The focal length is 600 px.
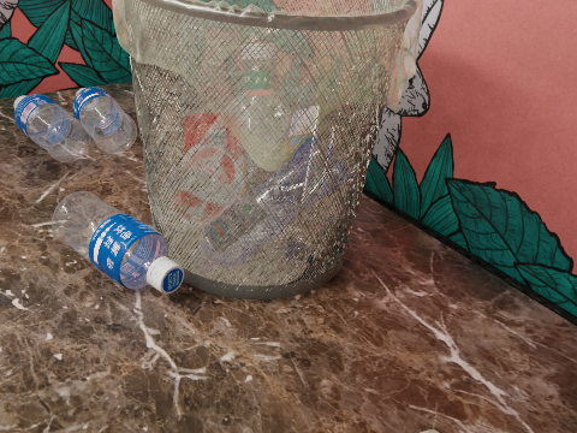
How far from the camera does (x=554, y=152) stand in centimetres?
64.5

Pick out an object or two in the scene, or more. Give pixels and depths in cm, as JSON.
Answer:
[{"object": "bin", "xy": [340, 235], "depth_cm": 61.7}, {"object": "clear plastic bottle", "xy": [137, 244], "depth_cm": 56.6}]

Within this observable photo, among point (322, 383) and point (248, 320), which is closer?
point (322, 383)

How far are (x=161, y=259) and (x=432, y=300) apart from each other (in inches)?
11.12

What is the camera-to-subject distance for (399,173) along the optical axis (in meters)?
0.822

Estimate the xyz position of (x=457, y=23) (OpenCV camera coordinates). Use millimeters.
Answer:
(196, -224, 704)

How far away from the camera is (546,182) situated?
0.659 m

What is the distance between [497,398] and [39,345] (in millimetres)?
399

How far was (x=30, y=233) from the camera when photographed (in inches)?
26.16

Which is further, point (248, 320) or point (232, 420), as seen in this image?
point (248, 320)

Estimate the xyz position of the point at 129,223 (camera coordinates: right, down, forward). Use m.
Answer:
(-0.157, 0.007, 0.585)

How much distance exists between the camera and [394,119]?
809 mm

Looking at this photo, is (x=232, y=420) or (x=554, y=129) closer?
(x=232, y=420)

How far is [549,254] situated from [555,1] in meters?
0.266

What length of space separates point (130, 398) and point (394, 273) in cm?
32.0

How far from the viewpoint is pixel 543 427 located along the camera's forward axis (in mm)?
497

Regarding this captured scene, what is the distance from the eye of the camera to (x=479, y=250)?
2.448 feet

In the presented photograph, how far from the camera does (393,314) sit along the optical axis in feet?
1.985
